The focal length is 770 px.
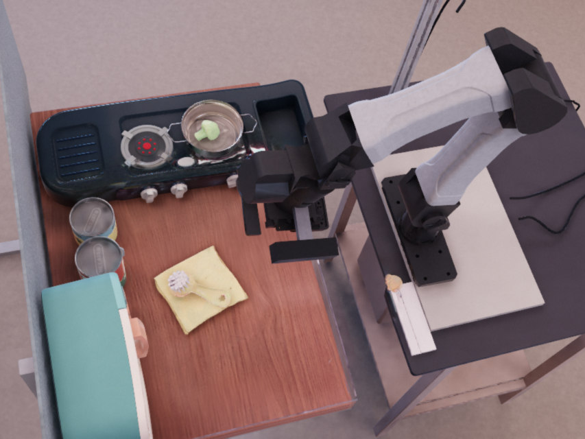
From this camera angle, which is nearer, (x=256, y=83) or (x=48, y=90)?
(x=256, y=83)

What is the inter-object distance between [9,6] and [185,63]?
0.548m

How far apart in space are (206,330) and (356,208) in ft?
3.350

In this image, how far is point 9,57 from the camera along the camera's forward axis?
3.955 ft

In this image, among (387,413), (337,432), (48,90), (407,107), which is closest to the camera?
(407,107)

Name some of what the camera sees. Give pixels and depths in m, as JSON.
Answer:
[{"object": "teal toy microwave", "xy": [92, 358], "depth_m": 0.960}, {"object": "yellow brush", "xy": [180, 285], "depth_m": 1.140}, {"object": "silver metal pot", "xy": [211, 108], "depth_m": 1.256}]

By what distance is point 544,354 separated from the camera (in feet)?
6.471

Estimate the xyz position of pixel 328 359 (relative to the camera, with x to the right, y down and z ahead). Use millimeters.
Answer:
(55, 211, 1154)

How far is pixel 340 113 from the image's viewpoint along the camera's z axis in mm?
924

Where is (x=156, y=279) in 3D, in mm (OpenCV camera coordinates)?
(-207, 91, 1170)

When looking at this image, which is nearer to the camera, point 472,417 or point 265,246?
point 265,246

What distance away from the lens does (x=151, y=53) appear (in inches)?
89.29

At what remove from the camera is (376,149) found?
0.909 m

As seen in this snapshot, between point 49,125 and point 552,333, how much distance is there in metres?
0.872

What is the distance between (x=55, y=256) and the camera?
1179 mm

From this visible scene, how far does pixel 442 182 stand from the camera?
1.072 metres

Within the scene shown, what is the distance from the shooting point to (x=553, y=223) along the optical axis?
131.7cm

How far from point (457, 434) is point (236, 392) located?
3.022 feet
